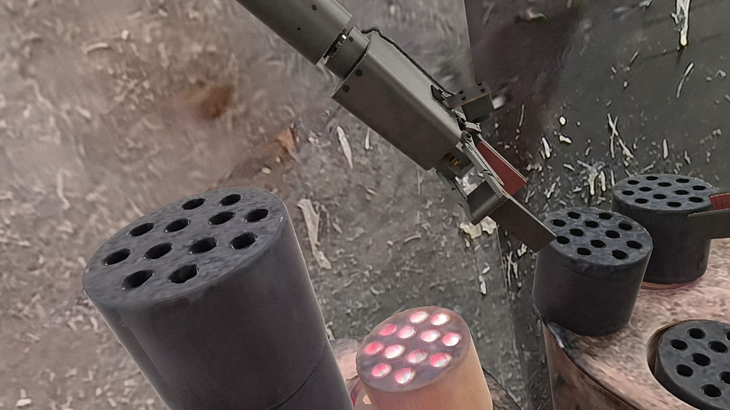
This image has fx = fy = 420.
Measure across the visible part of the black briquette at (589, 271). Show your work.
True span ≈ 13.3 cm
Opposite edges: (576, 334), (603, 209)
Apparent span = √((603 - 576)² + (334 - 209)²) = 128 px
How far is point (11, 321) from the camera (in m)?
0.523
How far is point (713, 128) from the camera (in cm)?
66.6
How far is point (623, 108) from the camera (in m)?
0.633
